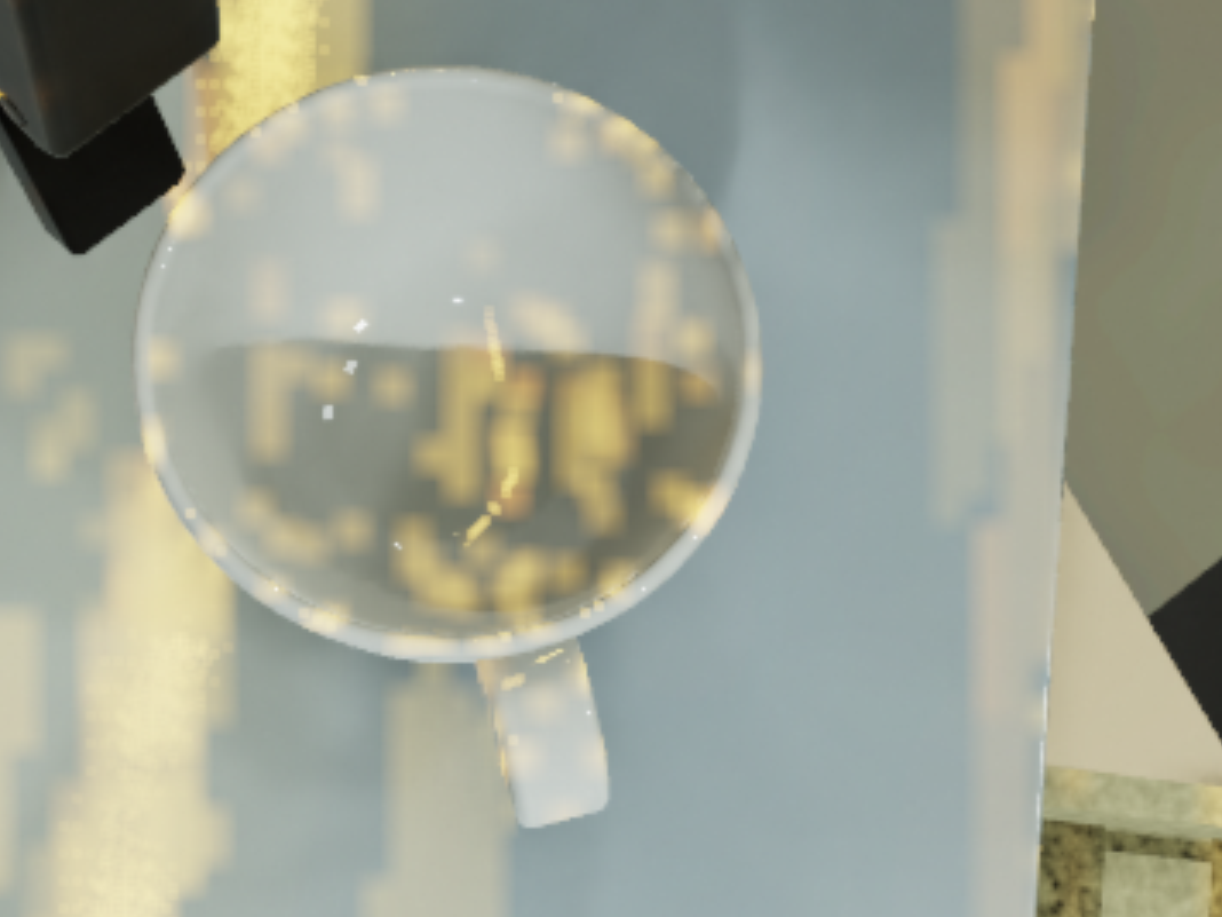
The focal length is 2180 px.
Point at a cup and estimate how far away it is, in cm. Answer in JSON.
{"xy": [547, 290], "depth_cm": 42.3}
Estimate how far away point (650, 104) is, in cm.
45.5
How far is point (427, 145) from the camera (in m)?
0.397
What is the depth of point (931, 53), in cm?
46.5
